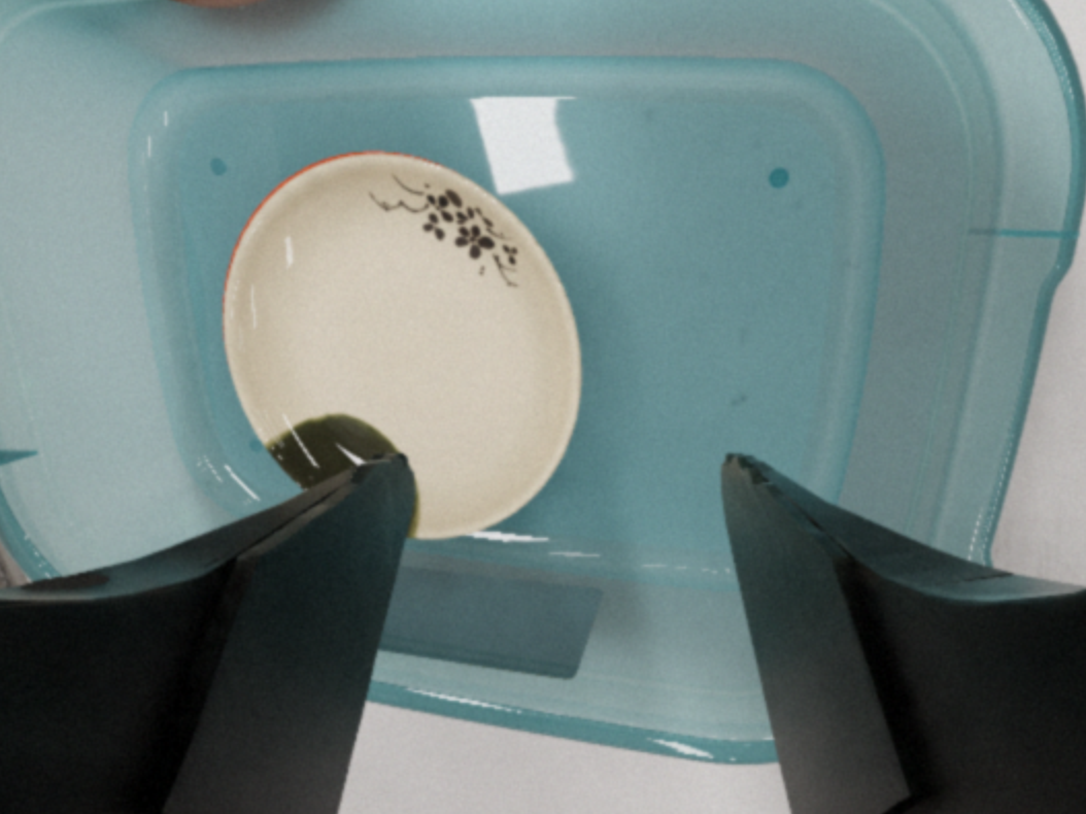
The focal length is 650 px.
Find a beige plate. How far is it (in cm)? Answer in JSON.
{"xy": [388, 310], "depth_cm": 25.5}
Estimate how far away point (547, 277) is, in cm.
22.5
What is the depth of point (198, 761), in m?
0.074
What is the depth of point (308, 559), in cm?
9.9
